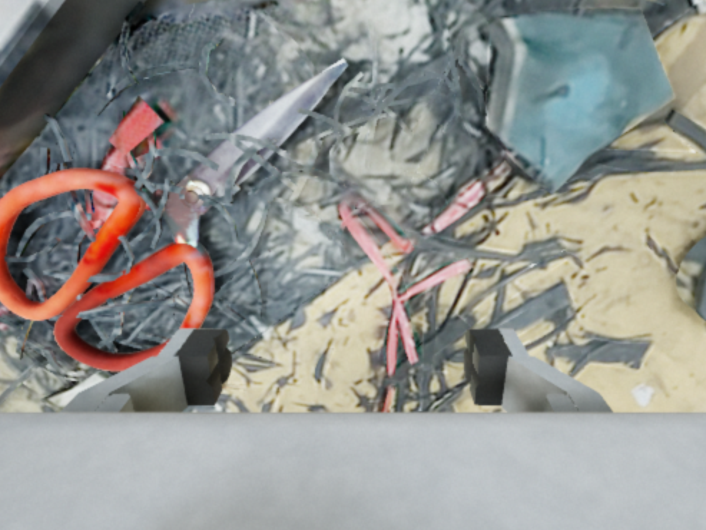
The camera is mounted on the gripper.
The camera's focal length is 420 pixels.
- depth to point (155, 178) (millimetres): 230
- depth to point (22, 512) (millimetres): 72
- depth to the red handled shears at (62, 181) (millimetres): 218
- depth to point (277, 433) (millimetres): 84
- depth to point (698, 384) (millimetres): 295
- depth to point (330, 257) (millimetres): 257
